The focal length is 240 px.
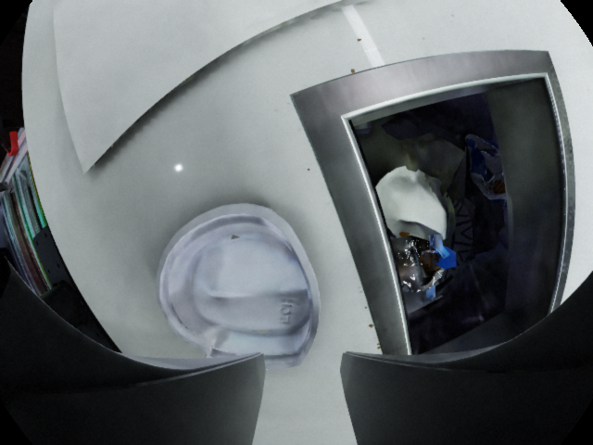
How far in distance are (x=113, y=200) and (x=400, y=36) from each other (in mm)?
170

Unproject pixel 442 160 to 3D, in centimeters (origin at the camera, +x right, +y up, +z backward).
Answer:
(20.0, 8.4, -27.6)

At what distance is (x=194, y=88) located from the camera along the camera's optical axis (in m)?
0.090

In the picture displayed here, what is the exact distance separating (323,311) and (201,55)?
5.36 inches

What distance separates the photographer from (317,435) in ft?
0.535

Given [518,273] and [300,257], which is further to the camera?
[518,273]

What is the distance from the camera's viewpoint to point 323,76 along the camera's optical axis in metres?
0.087

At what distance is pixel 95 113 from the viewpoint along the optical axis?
3.37 inches

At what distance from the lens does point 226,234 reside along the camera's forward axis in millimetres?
107

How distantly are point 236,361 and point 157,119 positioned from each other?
108 millimetres

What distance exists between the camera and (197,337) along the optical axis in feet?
0.347

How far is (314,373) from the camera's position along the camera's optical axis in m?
0.133

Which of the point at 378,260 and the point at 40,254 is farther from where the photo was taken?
the point at 40,254

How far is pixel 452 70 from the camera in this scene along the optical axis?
0.079 m

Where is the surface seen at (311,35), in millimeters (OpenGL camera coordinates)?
(7, 81, -81)

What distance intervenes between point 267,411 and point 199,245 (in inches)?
5.99

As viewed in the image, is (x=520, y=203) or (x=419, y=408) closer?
(x=419, y=408)
